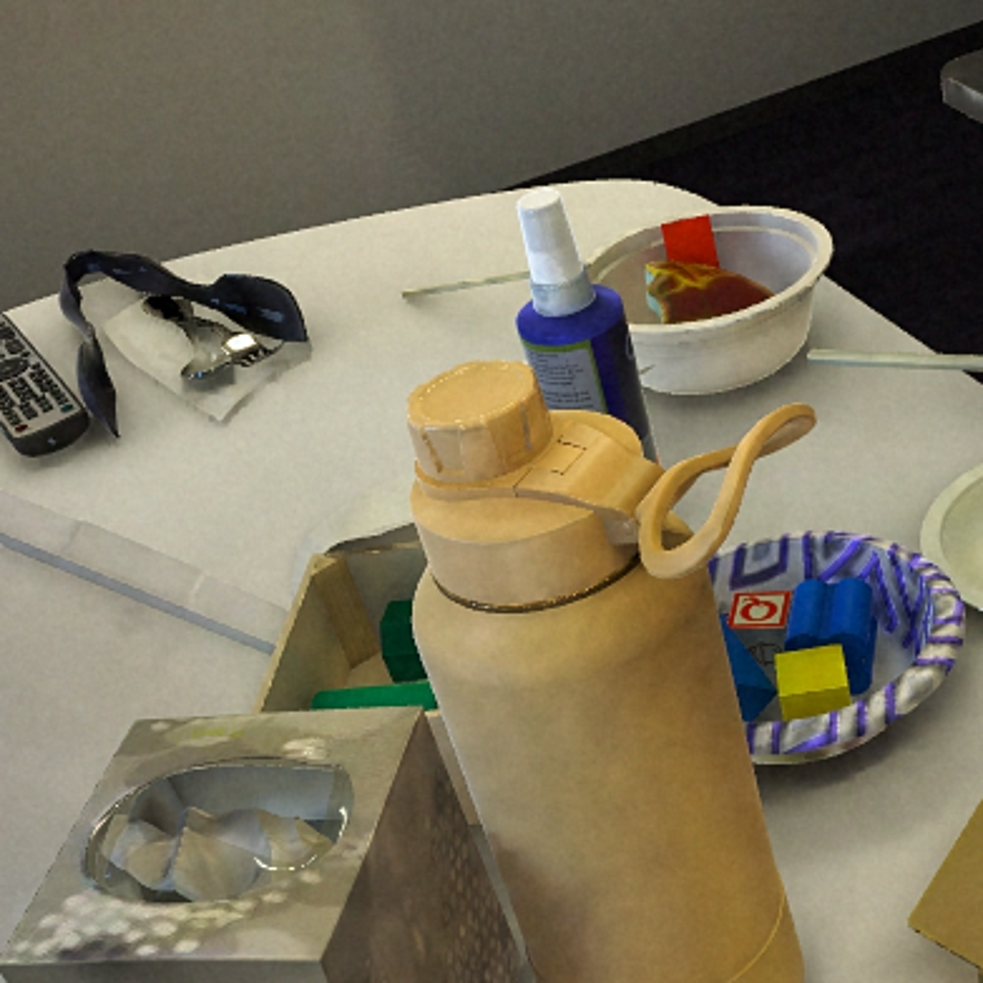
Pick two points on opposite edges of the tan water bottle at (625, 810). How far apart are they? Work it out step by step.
True size ≈ 8.9 cm
Edges: (487, 844), (756, 779)
Size in pixels = √((756 − 487)² + (844 − 779)²) = 277 px
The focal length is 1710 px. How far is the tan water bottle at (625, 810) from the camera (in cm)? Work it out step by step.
Distance from the camera = focal length × true size ÷ size in pixels = 1710 × 8.9 ÷ 277 = 54.9 cm
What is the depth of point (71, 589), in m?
0.76
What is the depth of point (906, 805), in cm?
69.0
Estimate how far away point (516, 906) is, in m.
0.57
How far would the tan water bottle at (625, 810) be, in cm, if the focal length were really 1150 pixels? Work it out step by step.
Distance from the camera = focal length × true size ÷ size in pixels = 1150 × 8.9 ÷ 277 = 36.9 cm
